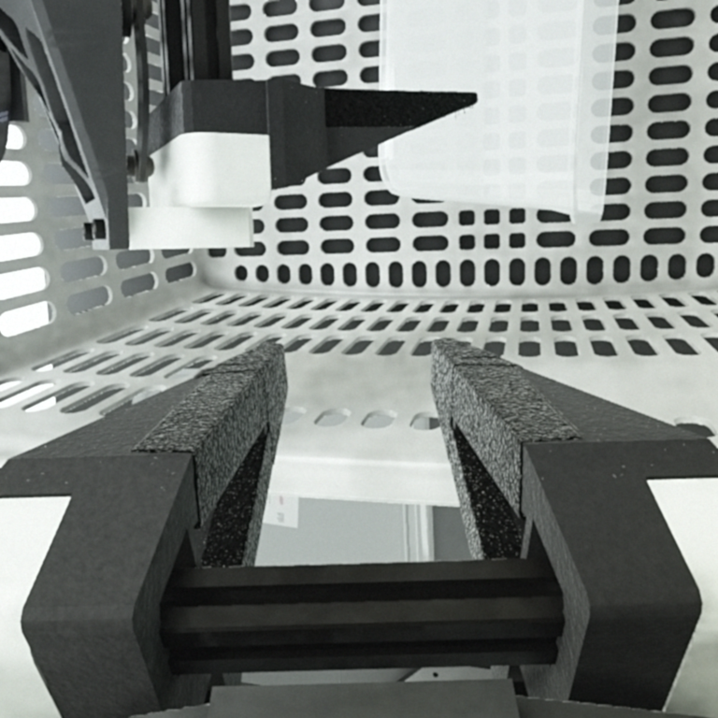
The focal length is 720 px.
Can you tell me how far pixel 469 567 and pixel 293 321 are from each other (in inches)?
11.85

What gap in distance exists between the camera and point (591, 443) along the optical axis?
101 millimetres

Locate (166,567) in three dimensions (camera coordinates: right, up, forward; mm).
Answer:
(-25, -27, 92)

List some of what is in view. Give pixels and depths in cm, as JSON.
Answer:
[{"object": "grey basket", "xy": [692, 388], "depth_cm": 24.8}]

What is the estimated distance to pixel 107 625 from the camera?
81 millimetres

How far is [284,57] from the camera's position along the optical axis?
428 millimetres

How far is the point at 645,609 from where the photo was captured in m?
0.080

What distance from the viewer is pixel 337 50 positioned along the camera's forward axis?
420 mm

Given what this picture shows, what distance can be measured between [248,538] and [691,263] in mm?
336

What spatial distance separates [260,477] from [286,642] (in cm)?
5.9

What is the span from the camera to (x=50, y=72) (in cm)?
16.9

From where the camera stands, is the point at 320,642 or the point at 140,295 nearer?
the point at 320,642

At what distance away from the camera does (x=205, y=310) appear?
41.4 cm

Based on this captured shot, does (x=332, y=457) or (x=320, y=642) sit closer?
(x=320, y=642)

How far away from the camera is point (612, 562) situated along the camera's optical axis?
0.084m

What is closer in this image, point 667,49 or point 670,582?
point 670,582

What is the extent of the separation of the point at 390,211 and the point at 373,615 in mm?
357

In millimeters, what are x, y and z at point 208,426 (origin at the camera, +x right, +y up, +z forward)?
(-23, -11, 112)
